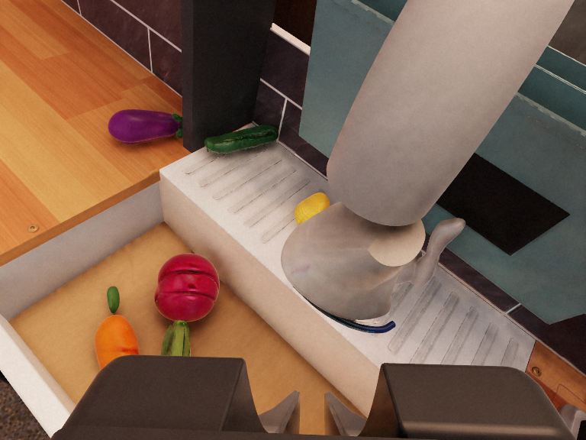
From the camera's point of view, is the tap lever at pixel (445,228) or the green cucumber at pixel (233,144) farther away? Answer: The green cucumber
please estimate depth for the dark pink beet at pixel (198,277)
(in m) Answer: ~0.290 m
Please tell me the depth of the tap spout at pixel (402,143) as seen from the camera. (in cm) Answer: ~6.7 cm
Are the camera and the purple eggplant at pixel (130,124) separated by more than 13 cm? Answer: Yes
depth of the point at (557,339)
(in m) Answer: ~0.282 m
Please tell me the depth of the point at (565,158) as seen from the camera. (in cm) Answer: ~17.7 cm
